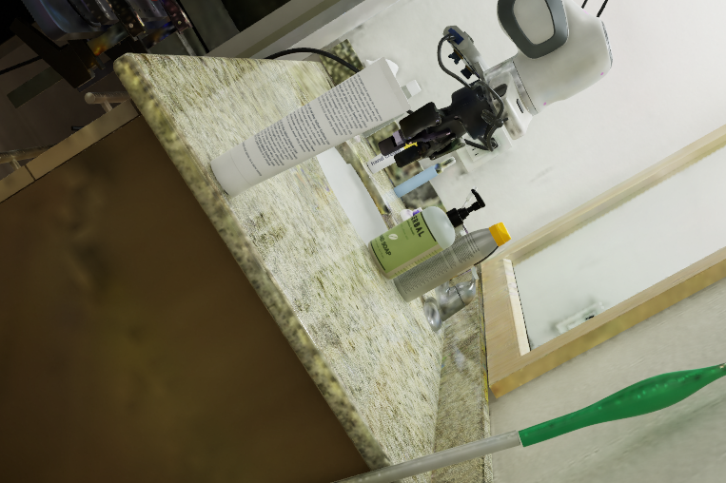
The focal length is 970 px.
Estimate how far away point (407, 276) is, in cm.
152.7
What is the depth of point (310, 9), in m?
2.076
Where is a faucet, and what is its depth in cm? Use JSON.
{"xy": [454, 304], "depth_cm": 169.1}
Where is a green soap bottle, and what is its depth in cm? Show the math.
Position in the image: (424, 224)
Endpoints: (401, 222), (423, 261)
Apparent size = sqrt((423 - 401)^2 + (261 - 222)^2) = 45 px
Physical size: about 6.8 cm
Distance from the camera = focal length * physical size / apparent size = 970 * 6.8 / 45 = 146.6 cm
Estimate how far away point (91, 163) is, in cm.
95.2
